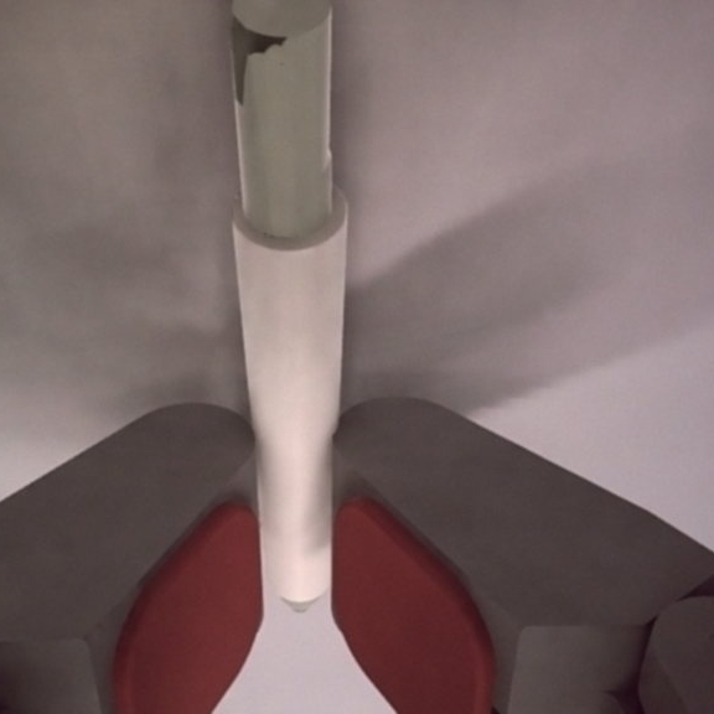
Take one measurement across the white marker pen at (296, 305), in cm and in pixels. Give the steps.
True span ~ 1.2 cm
Endpoints: (240, 306), (343, 305)
Span in the image = sqrt((343 - 240)**2 + (306 - 305)**2) = 103 px
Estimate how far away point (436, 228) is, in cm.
12.4
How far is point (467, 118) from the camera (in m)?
0.110
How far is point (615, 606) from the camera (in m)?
0.102
